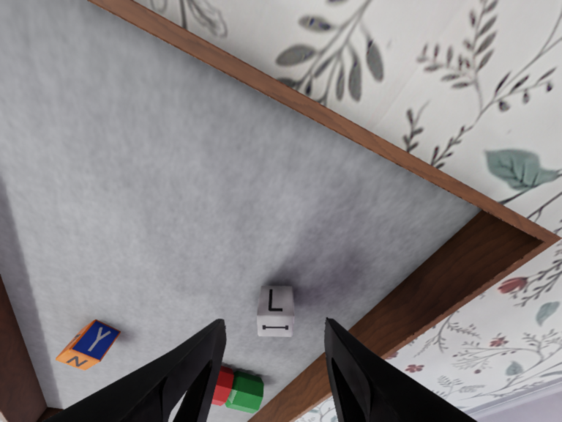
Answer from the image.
Relative to the claw's center line in the wrist camera, how far up or down is the faceted toy at <248, 390> in mm?
99 millimetres down.
Work out how far the gripper fingertips are from the white letter cube. Answer in mm.
Approximately 7 millimetres.
Need depth of the faceted toy at <248, 390> from the camera. Answer in mm.
Approximately 160 millimetres.
